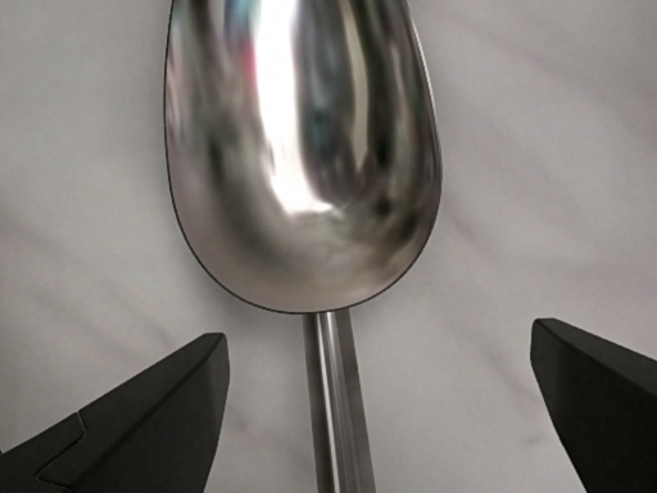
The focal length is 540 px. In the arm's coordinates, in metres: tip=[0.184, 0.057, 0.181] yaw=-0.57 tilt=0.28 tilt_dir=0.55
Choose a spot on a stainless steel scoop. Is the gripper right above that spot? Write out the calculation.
Stainless steel scoop: pixel (263, 127)
Where the gripper would land: (328, 274)
Error right in the image ≈ -0.023 m
Error up in the image ≈ 0.062 m
Image right, in the arm's axes = (cos(yaw), sin(yaw)) = (cos(-0.57), sin(-0.57)) = (0.842, -0.540)
Image up, in the arm's axes = (-sin(yaw), cos(yaw)) = (0.540, 0.842)
Move = error right * image right + error up * image up = -0.023 * (0.842, -0.540) + 0.062 * (0.540, 0.842) = (0.014, 0.065) m
Target = tip + move = (0.184, 0.057) + (0.014, 0.065) = (0.198, 0.122) m
Length of the move = sqrt(0.014^2 + 0.065^2) = 0.066 m
Lined up (within 0.02 m)? 0.066 >= 0.02, so no
